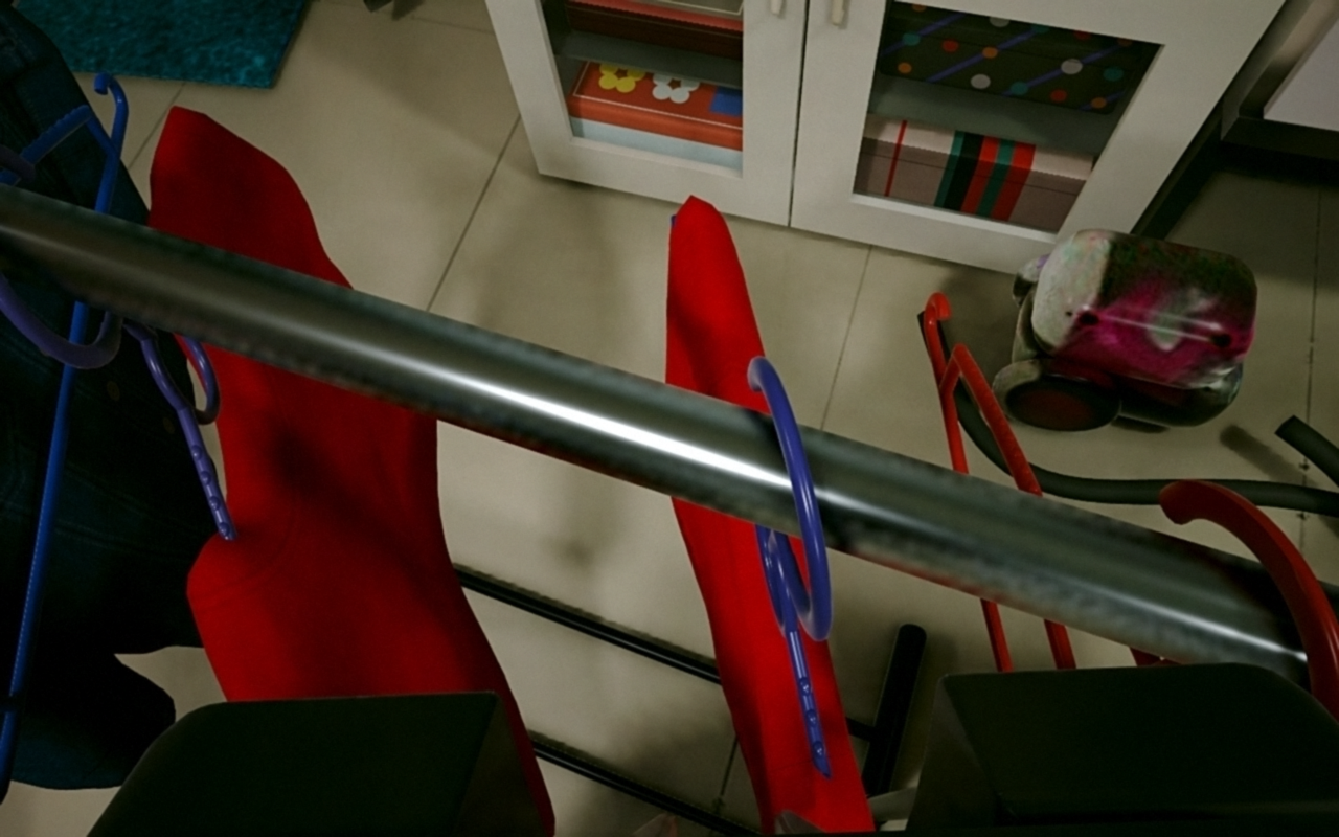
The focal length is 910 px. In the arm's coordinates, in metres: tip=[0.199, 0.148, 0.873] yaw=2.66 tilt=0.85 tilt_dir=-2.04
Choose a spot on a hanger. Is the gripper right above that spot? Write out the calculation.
Hanger: pixel (1303, 584)
Going straight down, the gripper lands at: (738, 816)
Error right in the picture ≈ 0.101 m
Error up in the picture ≈ 0.036 m
Picture right, in the arm's axes = (cos(yaw), sin(yaw)) = (cos(2.66), sin(2.66)) = (-0.886, 0.463)
Picture up, in the arm's axes = (-sin(yaw), cos(yaw)) = (-0.463, -0.886)
Move = error right × picture right + error up × picture up = 0.101 × (-0.886, 0.463) + 0.036 × (-0.463, -0.886) = (-0.106, 0.015) m
Target = tip + move = (0.199, 0.148) + (-0.106, 0.015) = (0.093, 0.163) m
Length of the move = √((-0.106)² + 0.015²) = 0.107 m
Lined up (within 0.02 m)? 0.107 ≥ 0.02, so no
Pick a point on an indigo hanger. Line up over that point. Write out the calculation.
Indigo hanger: pixel (771, 552)
Going straight down, the gripper lands at: (738, 816)
Error right in the picture ≈ 0.015 m
Error up in the picture ≈ 0.068 m
Picture right, in the arm's axes = (cos(yaw), sin(yaw)) = (cos(2.66), sin(2.66)) = (-0.886, 0.463)
Picture up, in the arm's axes = (-sin(yaw), cos(yaw)) = (-0.463, -0.886)
Move = error right × picture right + error up × picture up = 0.015 × (-0.886, 0.463) + 0.068 × (-0.463, -0.886) = (-0.045, -0.053) m
Target = tip + move = (0.199, 0.148) + (-0.045, -0.053) = (0.154, 0.095) m
Length of the move = √((-0.045)² + (-0.053)²) = 0.070 m
Lined up before the move (within 0.02 m)? 0.070 ≥ 0.02, so no
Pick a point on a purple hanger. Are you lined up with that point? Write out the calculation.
Purple hanger: pixel (8, 300)
Going straight down, the gripper lands at: (738, 816)
Error right in the picture ≈ -0.167 m
Error up in the picture ≈ 0.123 m
Picture right, in the arm's axes = (cos(yaw), sin(yaw)) = (cos(2.66), sin(2.66)) = (-0.886, 0.463)
Picture up, in the arm's axes = (-sin(yaw), cos(yaw)) = (-0.463, -0.886)
Move = error right × picture right + error up × picture up = -0.167 × (-0.886, 0.463) + 0.123 × (-0.463, -0.886) = (0.091, -0.186) m
Target = tip + move = (0.199, 0.148) + (0.091, -0.186) = (0.290, -0.038) m
Length of the move = √(0.091² + (-0.186)²) = 0.207 m
Lined up (within 0.02 m)? 0.207 ≥ 0.02, so no
